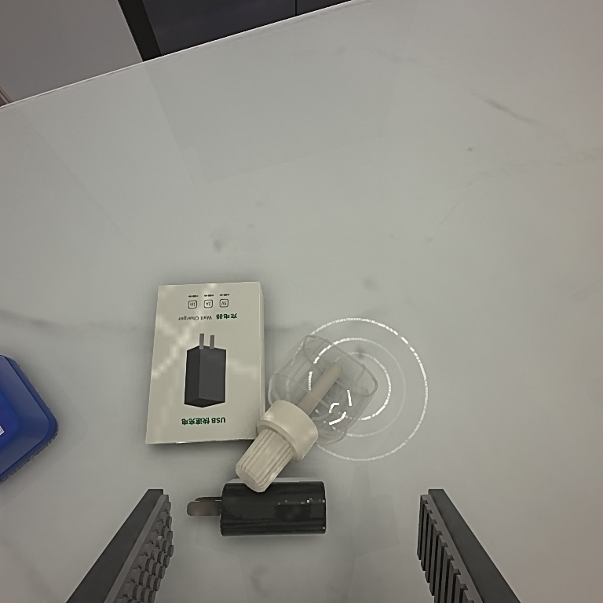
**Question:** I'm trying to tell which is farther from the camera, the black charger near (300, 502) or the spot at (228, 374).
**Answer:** Looks like the spot at (228, 374).

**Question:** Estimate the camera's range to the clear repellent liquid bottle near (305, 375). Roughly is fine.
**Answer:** About 7 inches from the camera.

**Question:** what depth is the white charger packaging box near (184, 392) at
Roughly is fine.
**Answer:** About 7 inches from the camera.

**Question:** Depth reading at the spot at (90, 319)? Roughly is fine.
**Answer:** That's 9 inches.

